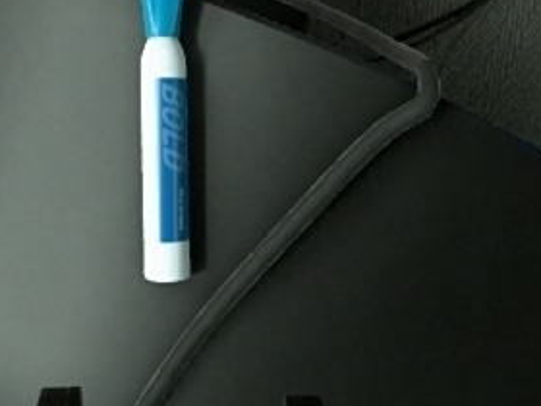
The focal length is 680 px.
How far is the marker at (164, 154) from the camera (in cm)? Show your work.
True size ≈ 9.4 cm
Endpoints: (162, 37), (167, 282)
Size in pixels = √((167 - 162)² + (282 - 37)²) = 245 px
Depth = focal length × true size / size in pixels = 680 × 9.4 / 245 = 26.1 cm
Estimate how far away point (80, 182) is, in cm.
28.4
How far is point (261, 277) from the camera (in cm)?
27.6
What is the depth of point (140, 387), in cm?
30.2
